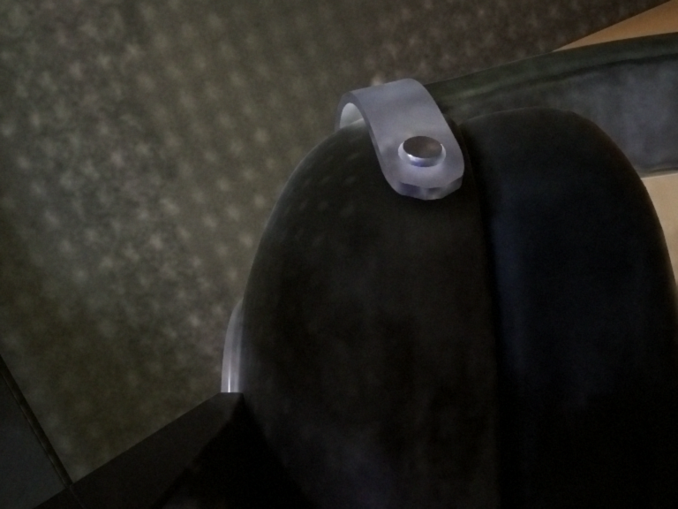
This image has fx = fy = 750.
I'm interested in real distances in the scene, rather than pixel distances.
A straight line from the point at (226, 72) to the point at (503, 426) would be 632 mm long.
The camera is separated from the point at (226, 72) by 677 mm.
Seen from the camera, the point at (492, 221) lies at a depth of 95 mm.
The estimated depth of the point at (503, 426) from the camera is 85 mm.
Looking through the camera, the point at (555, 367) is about 83 mm away.
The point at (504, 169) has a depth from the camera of 99 mm.
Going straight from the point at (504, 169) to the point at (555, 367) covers 29 mm.
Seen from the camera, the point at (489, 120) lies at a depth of 115 mm.
